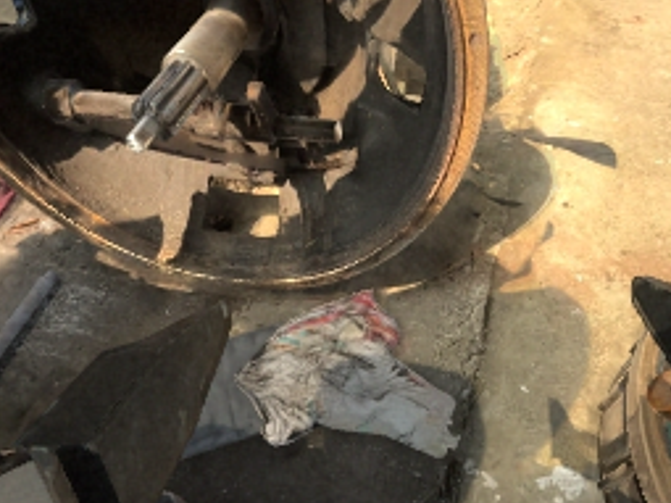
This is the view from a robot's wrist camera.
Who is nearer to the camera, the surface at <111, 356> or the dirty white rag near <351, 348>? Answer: The surface at <111, 356>
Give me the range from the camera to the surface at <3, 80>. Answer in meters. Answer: 0.576 m
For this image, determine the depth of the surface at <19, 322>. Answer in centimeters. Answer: 66.0 cm
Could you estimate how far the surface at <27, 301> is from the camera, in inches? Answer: 26.5 in
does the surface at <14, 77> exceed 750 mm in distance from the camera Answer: Nope
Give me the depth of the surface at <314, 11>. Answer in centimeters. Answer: 59.0 cm
